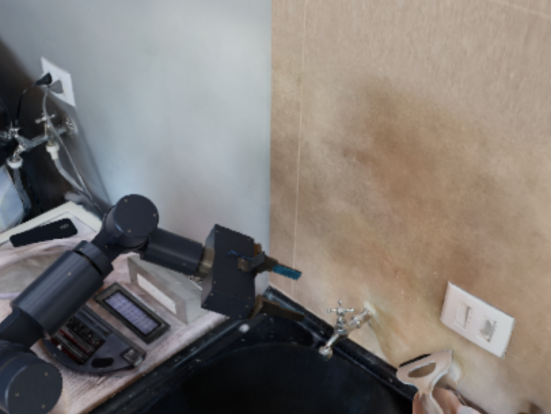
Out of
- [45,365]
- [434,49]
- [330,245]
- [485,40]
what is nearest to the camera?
[45,365]

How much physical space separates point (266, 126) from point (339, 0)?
1.060 feet

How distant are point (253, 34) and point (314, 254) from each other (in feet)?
1.371

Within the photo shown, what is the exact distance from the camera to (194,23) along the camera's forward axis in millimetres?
1356

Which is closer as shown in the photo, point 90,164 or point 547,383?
point 547,383

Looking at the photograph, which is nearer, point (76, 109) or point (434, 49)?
point (434, 49)

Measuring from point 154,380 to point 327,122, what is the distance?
0.577 metres

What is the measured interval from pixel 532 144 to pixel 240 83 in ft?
1.917

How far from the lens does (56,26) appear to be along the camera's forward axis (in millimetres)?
1728

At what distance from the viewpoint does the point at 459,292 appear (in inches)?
44.30

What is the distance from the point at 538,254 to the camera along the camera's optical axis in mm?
993

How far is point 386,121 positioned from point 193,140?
538mm

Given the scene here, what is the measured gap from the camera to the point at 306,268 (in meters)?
1.398

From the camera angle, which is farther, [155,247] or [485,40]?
[155,247]

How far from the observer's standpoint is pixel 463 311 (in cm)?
113.0

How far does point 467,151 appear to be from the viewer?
39.75 inches

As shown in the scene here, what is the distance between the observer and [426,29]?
978 millimetres

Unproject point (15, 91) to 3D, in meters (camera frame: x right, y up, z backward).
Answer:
(-0.728, 0.321, -2.059)

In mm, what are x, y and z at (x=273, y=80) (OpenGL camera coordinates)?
(-3, 216, -1244)

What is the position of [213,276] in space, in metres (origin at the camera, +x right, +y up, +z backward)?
(-0.095, -0.107, -1.102)

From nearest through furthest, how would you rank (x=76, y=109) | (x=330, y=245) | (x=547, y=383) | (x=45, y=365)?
(x=45, y=365), (x=547, y=383), (x=330, y=245), (x=76, y=109)

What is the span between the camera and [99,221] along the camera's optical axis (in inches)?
71.33

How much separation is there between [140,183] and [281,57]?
67.4 cm
